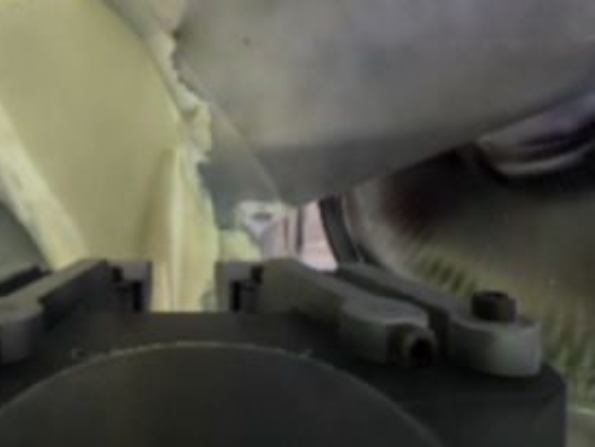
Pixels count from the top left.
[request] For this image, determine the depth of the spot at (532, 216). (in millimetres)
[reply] I'd say 266 millimetres.
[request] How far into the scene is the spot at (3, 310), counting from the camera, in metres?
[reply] 0.070 metres or so.
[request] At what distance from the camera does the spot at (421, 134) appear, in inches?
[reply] The spot at (421, 134) sits about 10.4 inches away.
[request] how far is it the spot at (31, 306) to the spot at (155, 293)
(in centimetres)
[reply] 13.1 centimetres
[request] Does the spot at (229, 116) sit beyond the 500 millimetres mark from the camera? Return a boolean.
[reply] false
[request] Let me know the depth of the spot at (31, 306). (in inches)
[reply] About 2.9 inches from the camera.
